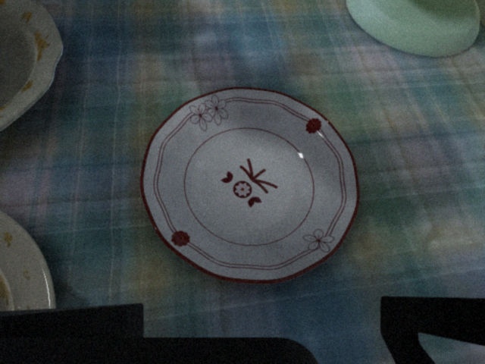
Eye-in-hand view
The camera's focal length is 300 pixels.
Compared with the fingertips, the white plate at (229, 155) sits off to the side by 2.0 cm left.
In the gripper's frame, the white plate at (229, 155) sits relative to its pointing line, up or down, at 7.3 cm up.
The hand-frame displacement from the fingertips to the spot at pixel (195, 7) is 6.8 cm left, 27.1 cm up and 28.2 cm forward.
The lateral correction needed for the spot at pixel (89, 108) is to the left.
Counting only the direction the gripper points, the white plate at (229, 155) is ahead of the jaw tips by 17.7 cm.
Distance from the claw tips to the spot at pixel (451, 341) is estimated at 21.5 cm.
Along where the gripper points, the separation between its tips and the spot at pixel (89, 108) is 19.7 cm.
